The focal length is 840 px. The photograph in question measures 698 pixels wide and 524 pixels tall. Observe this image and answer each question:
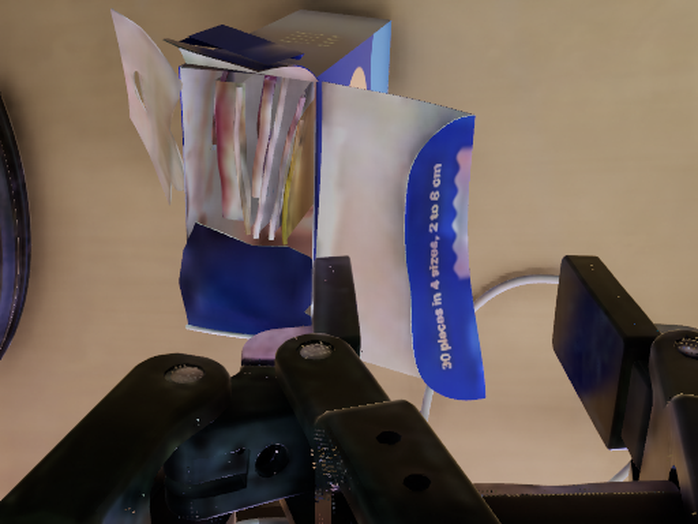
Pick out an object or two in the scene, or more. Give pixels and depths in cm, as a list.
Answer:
- white cable [495,288]: 31.2 cm

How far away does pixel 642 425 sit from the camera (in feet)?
0.426

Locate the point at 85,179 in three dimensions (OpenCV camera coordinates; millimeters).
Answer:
(-106, -33, 338)

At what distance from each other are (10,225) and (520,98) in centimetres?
20.1

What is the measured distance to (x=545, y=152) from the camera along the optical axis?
0.291 meters

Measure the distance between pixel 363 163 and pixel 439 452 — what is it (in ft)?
0.378

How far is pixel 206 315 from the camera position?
22.6cm

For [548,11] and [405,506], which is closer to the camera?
[405,506]

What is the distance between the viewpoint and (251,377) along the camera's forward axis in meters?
0.126

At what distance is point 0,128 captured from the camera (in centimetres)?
32.4

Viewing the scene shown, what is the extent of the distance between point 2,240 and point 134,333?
0.220 feet

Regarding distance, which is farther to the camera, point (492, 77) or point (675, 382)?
point (492, 77)

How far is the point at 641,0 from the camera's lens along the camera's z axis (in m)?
0.265

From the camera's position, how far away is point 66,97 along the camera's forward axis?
1.067 feet

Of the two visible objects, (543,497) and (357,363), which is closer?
(543,497)

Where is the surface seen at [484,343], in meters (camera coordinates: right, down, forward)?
(0.053, 0.031, 0.326)

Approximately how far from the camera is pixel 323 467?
0.102 m

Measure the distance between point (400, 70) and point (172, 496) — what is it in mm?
203
